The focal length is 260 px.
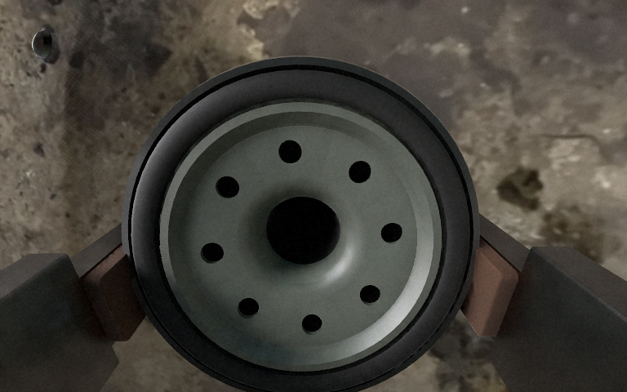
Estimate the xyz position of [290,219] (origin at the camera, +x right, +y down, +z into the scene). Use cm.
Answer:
(-0.8, 0.8, 9.4)

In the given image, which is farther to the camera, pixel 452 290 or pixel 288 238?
pixel 288 238

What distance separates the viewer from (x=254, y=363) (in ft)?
0.18

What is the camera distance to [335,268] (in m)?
0.06

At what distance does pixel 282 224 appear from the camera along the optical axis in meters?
0.08

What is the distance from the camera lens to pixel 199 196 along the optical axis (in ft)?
0.16

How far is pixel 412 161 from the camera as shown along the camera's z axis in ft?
0.15

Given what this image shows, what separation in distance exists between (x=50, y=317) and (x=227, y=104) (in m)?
0.04

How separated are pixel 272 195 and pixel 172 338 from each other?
3.5 centimetres

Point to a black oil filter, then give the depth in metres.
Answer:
[323, 272], 0.056 metres

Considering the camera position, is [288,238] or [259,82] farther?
[288,238]

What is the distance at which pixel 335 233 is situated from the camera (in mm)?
70

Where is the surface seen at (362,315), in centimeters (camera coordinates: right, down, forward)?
(1.0, 2.5, 5.4)

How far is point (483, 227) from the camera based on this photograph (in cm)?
5.5

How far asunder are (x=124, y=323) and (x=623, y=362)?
0.234 feet

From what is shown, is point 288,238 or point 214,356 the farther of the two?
point 288,238

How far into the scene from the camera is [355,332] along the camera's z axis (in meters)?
0.05
